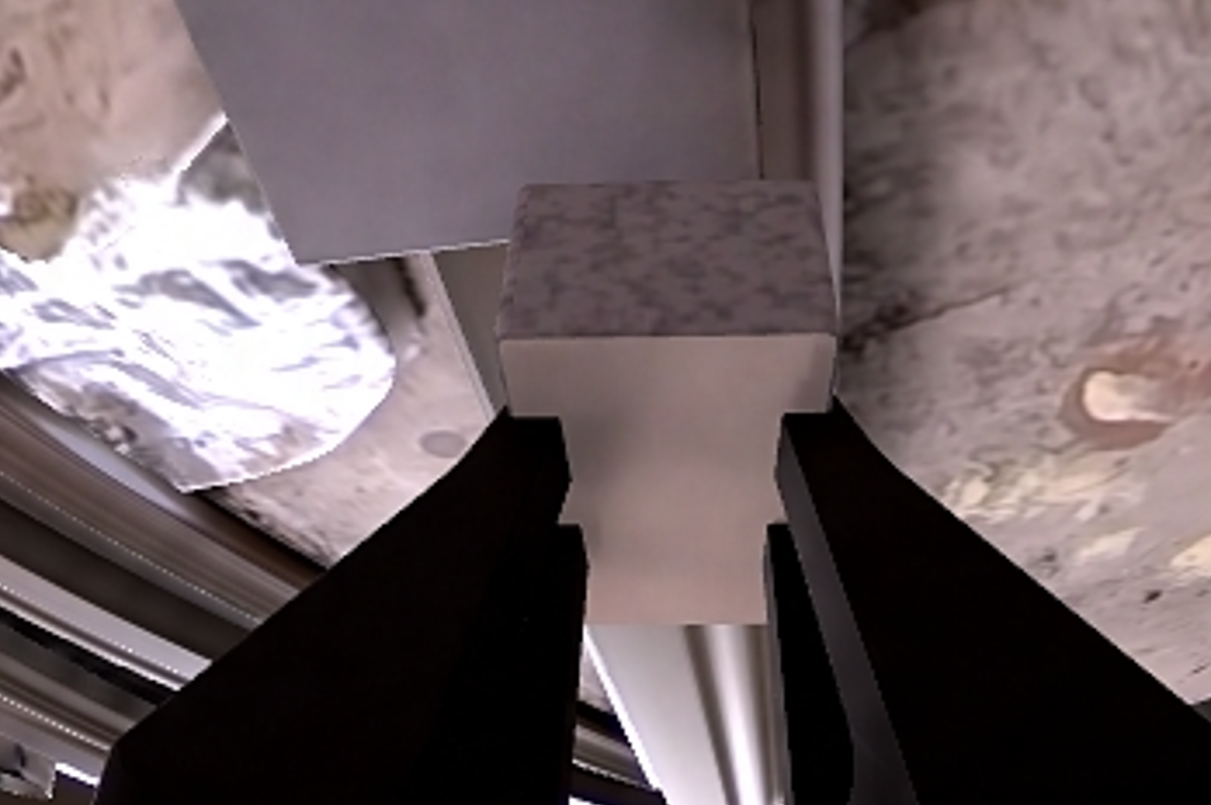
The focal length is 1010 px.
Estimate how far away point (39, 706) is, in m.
0.381
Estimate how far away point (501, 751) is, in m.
0.094
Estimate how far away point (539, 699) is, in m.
0.097
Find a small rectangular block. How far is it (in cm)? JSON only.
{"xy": [685, 376], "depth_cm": 8.9}
